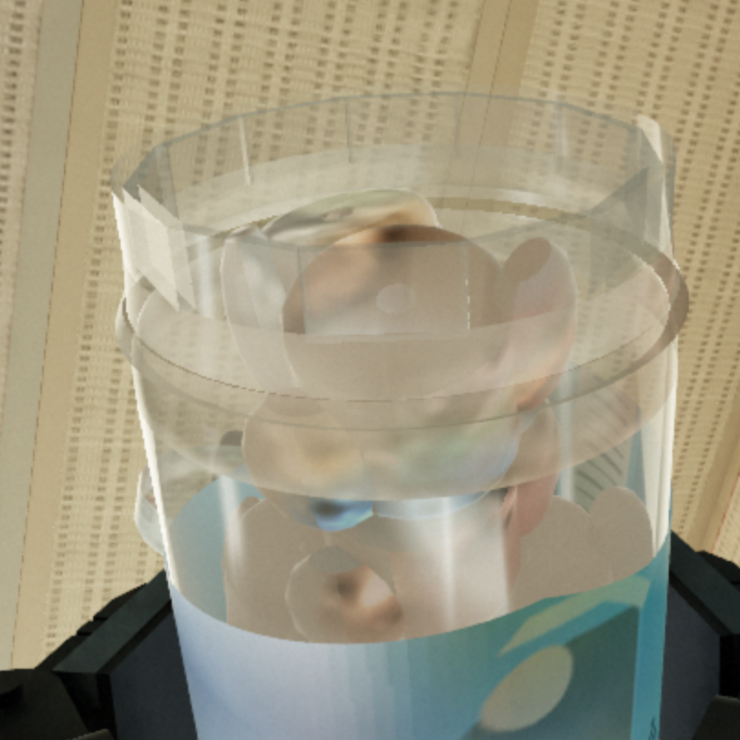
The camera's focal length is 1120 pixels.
The spot at pixel <631, 42> has a depth from the camera of 49.0 inches.
The image puts the spot at pixel <227, 19> at a depth of 43.8 inches.
A string stretched from the spot at pixel <64, 68> to the spot at pixel <327, 28> would measure 10.3 inches.
distance from the spot at pixel <234, 72> to the spot at pixel <631, 42> is roughly 17.6 inches
In the real scene, the spot at pixel <527, 19> and the spot at pixel <86, 463> are separated by 26.5 inches, point to point.
